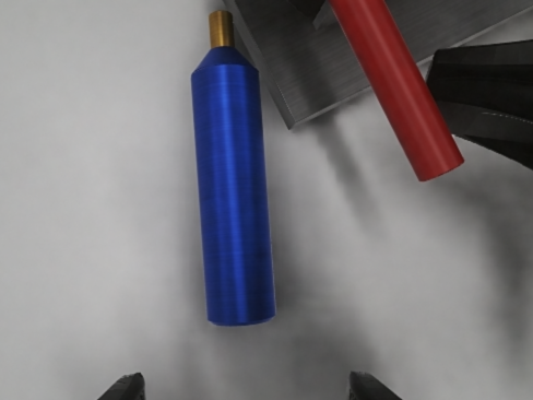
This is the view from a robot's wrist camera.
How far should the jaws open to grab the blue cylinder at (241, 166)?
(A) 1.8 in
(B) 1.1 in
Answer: (B) 1.1 in
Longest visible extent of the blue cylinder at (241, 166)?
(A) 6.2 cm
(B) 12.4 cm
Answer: (B) 12.4 cm
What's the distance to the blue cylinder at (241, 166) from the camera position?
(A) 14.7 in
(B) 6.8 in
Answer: (B) 6.8 in
